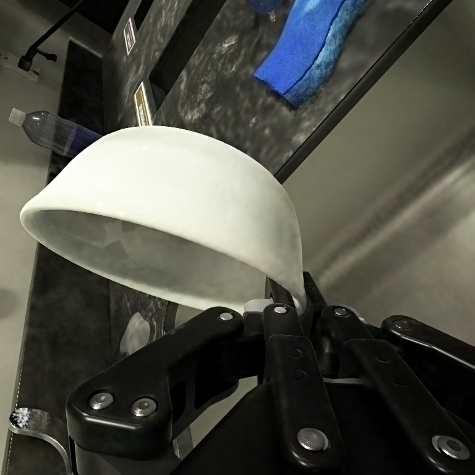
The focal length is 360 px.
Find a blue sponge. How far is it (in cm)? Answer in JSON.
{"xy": [284, 72], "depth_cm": 30.3}
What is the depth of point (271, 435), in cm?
7.6
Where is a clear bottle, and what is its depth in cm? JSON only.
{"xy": [66, 131], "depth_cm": 58.8}
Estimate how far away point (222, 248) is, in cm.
10.1
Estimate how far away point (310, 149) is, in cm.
29.8
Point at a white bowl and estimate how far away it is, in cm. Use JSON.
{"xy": [120, 212], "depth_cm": 9.9}
